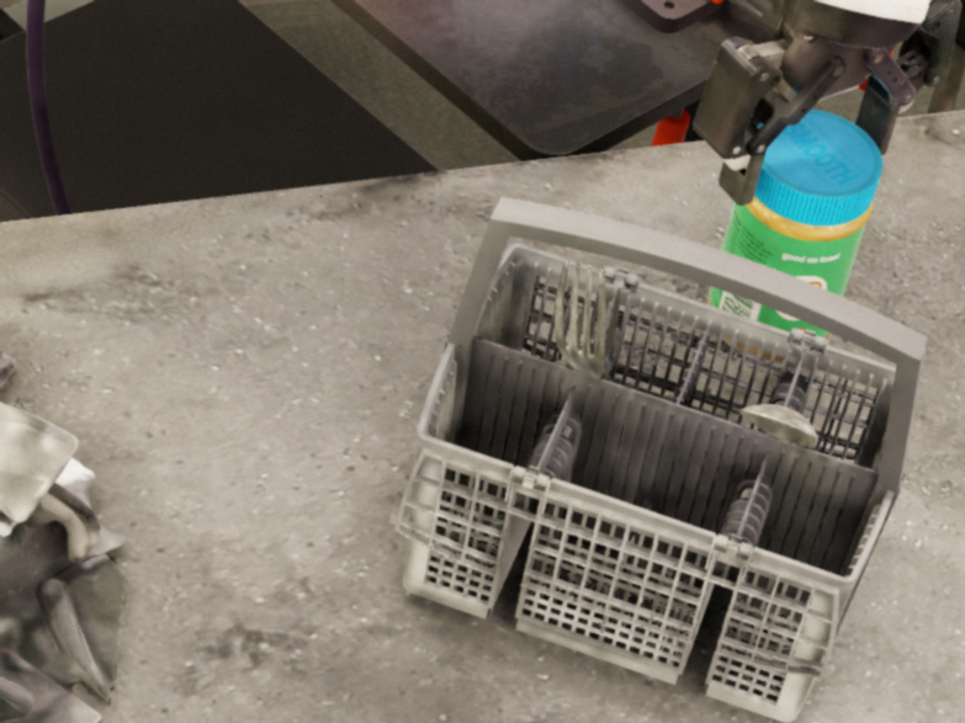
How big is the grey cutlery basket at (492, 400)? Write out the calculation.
Physical size ≈ 22.8 cm
Edges: (435, 376), (882, 531)
Size in the image = √((882 - 435)² + (531 - 376)²) = 473 px
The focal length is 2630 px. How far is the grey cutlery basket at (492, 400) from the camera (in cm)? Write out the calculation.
Distance from the camera = focal length · physical size / size in the image = 2630 · 22.8 / 473 = 126.8 cm
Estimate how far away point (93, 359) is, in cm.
139.0
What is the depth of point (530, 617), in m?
1.300
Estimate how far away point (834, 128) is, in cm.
142.1
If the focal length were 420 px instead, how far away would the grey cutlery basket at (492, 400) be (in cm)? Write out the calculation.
Distance from the camera = focal length · physical size / size in the image = 420 · 22.8 / 473 = 20.2 cm
